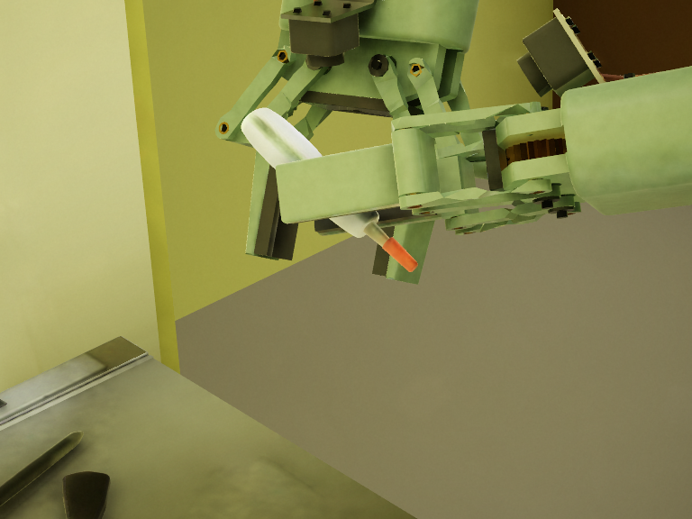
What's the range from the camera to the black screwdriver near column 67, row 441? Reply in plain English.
The estimated depth of the black screwdriver near column 67, row 441 from the camera is 3 feet.

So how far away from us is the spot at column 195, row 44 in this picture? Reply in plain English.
The depth of the spot at column 195, row 44 is 8 feet.

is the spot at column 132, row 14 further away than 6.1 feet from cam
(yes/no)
No.

